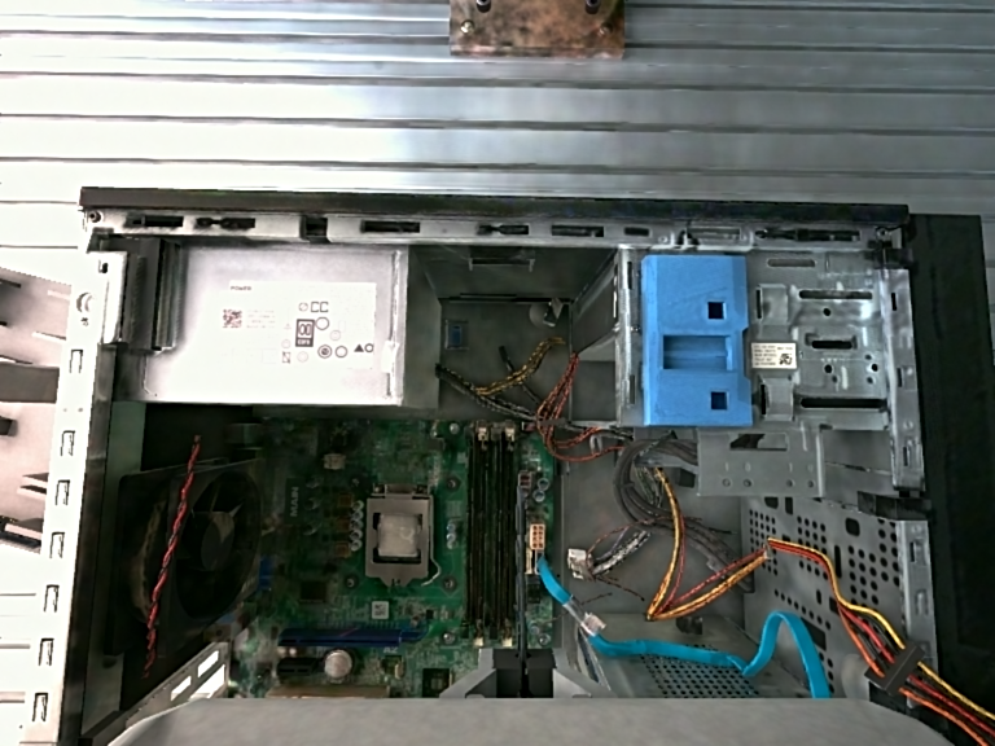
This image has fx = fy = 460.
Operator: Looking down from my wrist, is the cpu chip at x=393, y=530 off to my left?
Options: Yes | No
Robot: Yes
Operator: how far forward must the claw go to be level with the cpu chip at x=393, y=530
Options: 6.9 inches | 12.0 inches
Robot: 6.9 inches
